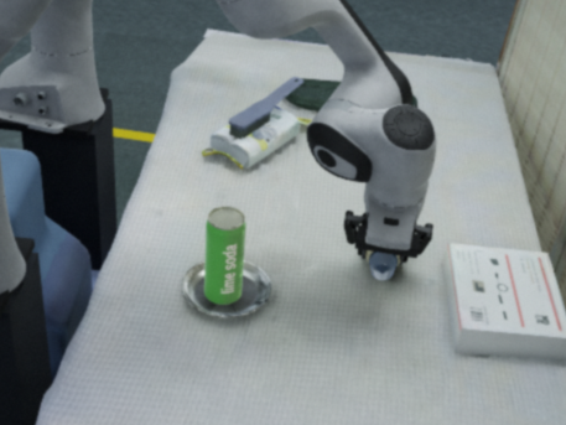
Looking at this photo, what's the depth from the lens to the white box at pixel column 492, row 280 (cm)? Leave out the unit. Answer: 136
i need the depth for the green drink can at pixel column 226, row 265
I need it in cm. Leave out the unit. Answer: 128
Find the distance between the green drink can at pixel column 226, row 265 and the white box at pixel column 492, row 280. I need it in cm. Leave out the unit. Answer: 41
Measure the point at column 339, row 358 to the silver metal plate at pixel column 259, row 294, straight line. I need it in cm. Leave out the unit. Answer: 17
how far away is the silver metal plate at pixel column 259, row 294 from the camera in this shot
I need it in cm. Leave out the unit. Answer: 136
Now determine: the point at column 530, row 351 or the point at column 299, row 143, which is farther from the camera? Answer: point at column 299, row 143
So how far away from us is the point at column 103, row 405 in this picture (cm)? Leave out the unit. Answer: 116
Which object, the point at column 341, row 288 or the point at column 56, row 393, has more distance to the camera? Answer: point at column 341, row 288
